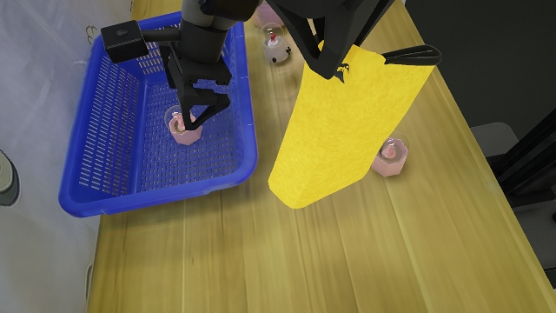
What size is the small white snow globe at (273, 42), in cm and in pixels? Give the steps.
Real size ≈ 7.0 cm
Edges: (266, 24), (281, 61)
Size in the image = sqrt((281 - 266)^2 + (61 - 24)^2) = 40 px
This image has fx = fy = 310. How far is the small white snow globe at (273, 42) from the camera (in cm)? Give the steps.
Distance from the camera = focal length * real size / size in the image = 310 * 7.0 / 40 = 54.2 cm
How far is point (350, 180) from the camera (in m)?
0.282
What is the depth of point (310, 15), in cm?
8.1
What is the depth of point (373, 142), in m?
0.239
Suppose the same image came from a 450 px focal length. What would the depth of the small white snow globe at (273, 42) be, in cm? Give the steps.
Distance from the camera = focal length * real size / size in the image = 450 * 7.0 / 40 = 78.8 cm
